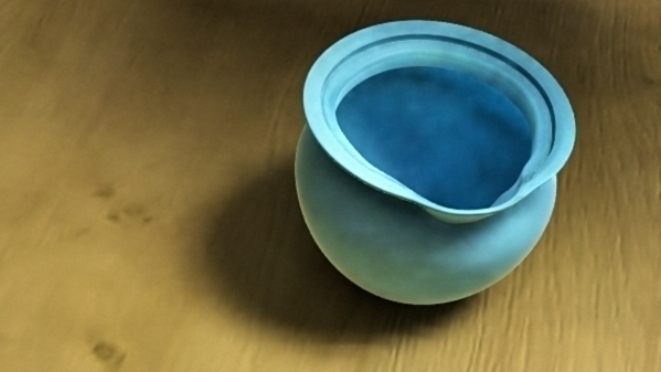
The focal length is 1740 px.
the surface at <397, 200> camera distance	0.619 m
the small blue pot near <426, 147> distance from viewpoint	0.708 m
the surface at <520, 145> distance to camera	0.688 m
